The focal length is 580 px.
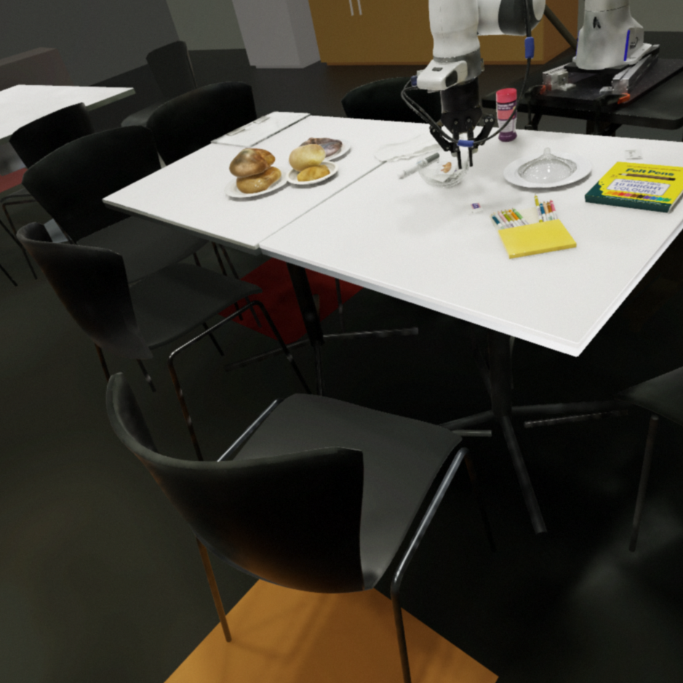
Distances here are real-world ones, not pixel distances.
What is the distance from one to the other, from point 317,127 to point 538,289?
1201 mm

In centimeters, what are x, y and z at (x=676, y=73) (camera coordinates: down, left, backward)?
(-74.5, -93.1, -159.9)

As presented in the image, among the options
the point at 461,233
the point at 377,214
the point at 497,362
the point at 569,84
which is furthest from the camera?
the point at 569,84

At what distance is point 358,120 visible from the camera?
1.891m

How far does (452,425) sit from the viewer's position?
1.686 m

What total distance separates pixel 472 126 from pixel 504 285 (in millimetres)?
376

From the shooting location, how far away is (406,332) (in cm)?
213.5

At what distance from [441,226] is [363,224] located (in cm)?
18.2

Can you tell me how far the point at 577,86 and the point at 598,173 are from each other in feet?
1.833

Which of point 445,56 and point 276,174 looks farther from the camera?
point 276,174

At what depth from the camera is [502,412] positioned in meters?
1.634

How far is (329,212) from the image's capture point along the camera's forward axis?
138.0cm

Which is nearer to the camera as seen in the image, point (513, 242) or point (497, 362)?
point (513, 242)

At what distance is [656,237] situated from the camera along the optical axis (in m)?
1.020

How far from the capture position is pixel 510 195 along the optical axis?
49.60 inches

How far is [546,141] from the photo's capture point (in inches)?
57.12

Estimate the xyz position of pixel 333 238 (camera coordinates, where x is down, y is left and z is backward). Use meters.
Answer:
(-0.224, 0.017, -1.266)
